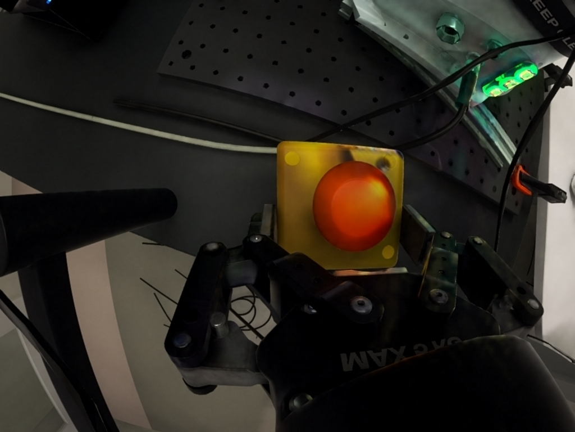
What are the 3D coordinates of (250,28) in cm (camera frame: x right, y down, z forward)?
(-3.6, -18.5, 21.4)

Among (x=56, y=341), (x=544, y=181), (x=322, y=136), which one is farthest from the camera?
(x=544, y=181)

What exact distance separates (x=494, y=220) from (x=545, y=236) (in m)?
0.164

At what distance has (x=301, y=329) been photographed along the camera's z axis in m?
0.072

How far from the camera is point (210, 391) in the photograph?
0.232 ft

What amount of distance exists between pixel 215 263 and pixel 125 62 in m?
0.275

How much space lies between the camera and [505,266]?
0.293ft

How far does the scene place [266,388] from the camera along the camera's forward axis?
0.068 meters

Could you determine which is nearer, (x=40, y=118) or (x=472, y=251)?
(x=472, y=251)

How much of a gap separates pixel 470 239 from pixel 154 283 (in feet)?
3.809

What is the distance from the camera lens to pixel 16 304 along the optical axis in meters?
0.747

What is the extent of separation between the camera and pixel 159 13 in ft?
0.711

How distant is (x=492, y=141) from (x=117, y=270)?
4.289 ft

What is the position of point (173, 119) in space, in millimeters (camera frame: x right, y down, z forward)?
(-113, -96, 234)

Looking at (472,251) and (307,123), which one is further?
(307,123)

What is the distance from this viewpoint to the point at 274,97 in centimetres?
22.4

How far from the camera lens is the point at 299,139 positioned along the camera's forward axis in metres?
0.241

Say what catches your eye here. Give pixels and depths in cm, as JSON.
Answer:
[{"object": "stop button", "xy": [323, 206], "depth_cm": 10.6}]
